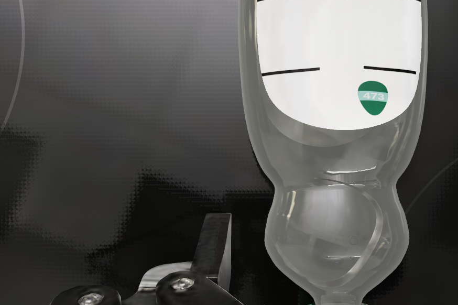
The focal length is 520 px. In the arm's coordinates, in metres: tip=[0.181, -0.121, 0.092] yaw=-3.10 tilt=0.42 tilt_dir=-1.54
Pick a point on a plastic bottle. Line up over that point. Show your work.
Plastic bottle: at (348, 13)
Where the gripper would land: (341, 224)
Offset right in the image ≈ 0.001 m
Offset up in the image ≈ 0.090 m
Image right, in the arm's axes = (cos(yaw), sin(yaw)) = (cos(-3.10), sin(-3.10)) = (-0.999, -0.042)
Image up, in the arm's axes = (-sin(yaw), cos(yaw)) = (0.042, -0.999)
Move = offset right × image right + offset up × image up = 0.001 × (-0.999, -0.042) + 0.090 × (0.042, -0.999) = (0.003, -0.090) m
New position = tip + move = (0.181, -0.121) + (0.003, -0.090) = (0.184, -0.211) m
Distance to move = √(0.003² + (-0.090)²) = 0.090 m
Lined up before the move (within 0.02 m)? 0.090 ≥ 0.02, so no
